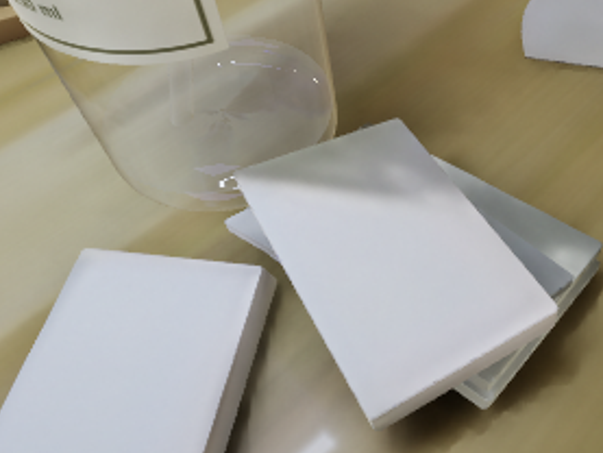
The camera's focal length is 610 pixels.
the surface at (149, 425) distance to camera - 11.7 cm
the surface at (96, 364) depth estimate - 12.6 cm
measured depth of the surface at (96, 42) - 11.2 cm
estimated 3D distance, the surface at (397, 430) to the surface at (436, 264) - 3.3 cm
